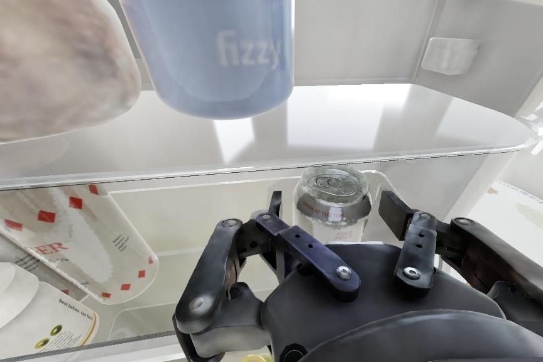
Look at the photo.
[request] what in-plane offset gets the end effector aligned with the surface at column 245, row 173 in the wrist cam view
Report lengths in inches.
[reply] 3.1 inches to the left, 0.3 inches up
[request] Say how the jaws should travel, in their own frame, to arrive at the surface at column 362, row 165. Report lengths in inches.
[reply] 1.8 inches to the right, 0.4 inches up, 2.1 inches forward
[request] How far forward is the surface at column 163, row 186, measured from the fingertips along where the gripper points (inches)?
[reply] 1.2 inches
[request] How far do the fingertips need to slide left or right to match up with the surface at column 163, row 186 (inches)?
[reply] 6.3 inches to the left
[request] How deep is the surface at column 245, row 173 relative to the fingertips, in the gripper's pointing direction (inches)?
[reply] 1.5 inches
